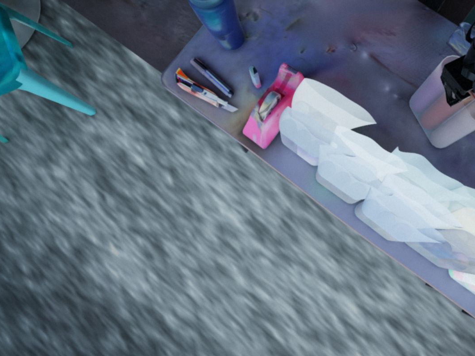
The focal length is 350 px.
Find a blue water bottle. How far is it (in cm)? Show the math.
Pixel: (227, 18)
Endpoints: (206, 28), (236, 9)
Span in the image = √((236 - 206)² + (28 - 9)²) = 36 px
Physical span ≈ 8.2 cm
Distance from the camera = focal length · physical span / span in the image = 350 · 8.2 / 36 = 79.7 cm
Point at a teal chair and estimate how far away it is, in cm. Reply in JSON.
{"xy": [14, 76], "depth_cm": 129.7}
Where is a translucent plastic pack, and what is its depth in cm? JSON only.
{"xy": [392, 225], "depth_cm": 66.0}
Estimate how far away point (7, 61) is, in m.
1.303
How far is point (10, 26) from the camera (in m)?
1.357
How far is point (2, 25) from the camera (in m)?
1.322
